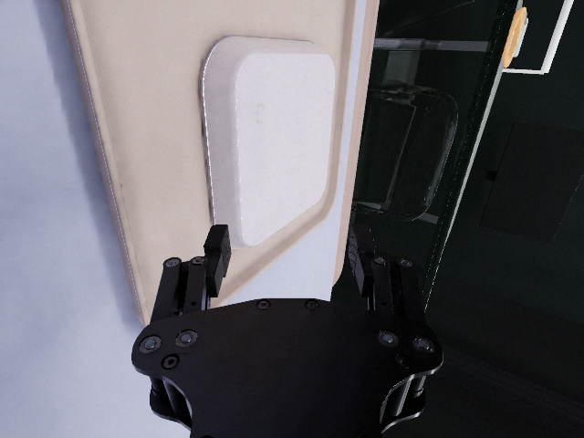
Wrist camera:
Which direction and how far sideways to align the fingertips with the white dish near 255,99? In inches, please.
0.8 in left, more or less.
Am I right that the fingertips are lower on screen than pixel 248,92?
Yes.
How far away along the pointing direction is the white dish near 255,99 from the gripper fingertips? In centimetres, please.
Around 8.2 cm to go.
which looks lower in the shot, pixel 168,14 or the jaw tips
The jaw tips are lower in the shot.
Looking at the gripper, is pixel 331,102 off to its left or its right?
Pretty sure it's right.
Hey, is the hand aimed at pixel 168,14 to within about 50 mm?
no
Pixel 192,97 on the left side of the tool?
yes
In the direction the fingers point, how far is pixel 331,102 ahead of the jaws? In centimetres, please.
Pixel 331,102 is 17.3 cm ahead.
